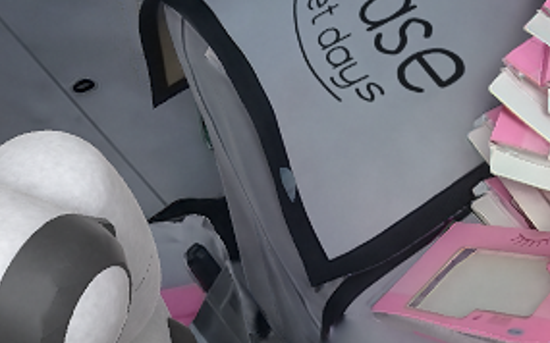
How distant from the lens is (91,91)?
85.47 inches

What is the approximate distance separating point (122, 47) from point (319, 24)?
3.632ft

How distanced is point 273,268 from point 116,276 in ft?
2.472

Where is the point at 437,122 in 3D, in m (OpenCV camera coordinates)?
(0.177, -0.054, 1.285)

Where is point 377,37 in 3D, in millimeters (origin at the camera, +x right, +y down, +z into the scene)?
(106, -139, 1223)

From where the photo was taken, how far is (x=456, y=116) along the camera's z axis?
4.257ft

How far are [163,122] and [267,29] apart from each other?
3.132 feet

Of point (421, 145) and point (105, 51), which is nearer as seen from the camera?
point (421, 145)

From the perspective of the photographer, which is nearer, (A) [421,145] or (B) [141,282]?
(B) [141,282]

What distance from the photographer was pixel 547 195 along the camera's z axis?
1243 millimetres

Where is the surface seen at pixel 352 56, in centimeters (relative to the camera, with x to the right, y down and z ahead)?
(7.9, -11.8, 121.1)

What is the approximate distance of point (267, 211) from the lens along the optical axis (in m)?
1.255

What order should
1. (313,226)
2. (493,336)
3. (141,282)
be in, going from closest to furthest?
1. (141,282)
2. (493,336)
3. (313,226)

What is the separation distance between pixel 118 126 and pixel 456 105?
37.15 inches

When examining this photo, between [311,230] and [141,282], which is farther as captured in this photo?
[311,230]

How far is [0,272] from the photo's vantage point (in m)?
0.638

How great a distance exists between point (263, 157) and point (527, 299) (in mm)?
304

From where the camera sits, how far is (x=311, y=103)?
1.196m

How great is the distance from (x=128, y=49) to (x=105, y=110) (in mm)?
161

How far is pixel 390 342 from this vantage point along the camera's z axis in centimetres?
122.6

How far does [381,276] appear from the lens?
1.285 meters

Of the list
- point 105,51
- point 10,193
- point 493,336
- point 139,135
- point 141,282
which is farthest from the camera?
point 105,51

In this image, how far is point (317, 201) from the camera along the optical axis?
1.240 m
